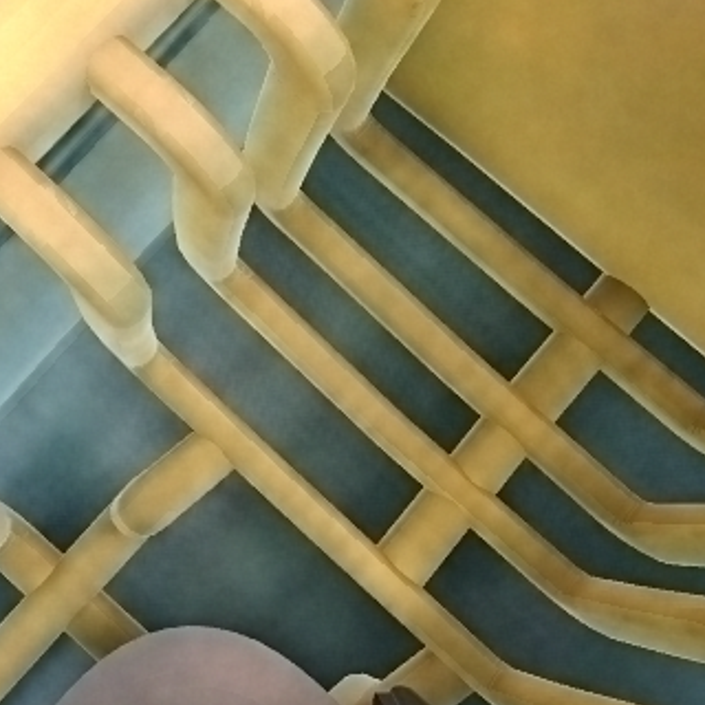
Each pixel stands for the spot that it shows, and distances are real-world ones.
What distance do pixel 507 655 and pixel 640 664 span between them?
0.042 ft

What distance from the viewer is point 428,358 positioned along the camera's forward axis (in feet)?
0.37

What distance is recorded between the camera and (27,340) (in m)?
0.11

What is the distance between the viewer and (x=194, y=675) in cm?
10.6

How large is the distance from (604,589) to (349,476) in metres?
0.03

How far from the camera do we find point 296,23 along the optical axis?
0.07m

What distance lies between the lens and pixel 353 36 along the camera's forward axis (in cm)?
9.0

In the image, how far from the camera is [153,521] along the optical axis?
11.0cm

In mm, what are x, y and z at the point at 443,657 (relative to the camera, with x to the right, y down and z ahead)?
(7, 24, 111)

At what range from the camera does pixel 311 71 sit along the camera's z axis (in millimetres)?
75

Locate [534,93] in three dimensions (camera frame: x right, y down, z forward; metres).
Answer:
(0.013, -0.019, 0.101)

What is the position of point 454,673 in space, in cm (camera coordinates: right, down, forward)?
(0.8, 2.5, 11.2)

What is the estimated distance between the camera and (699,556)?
107 mm

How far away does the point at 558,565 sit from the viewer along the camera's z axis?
113mm
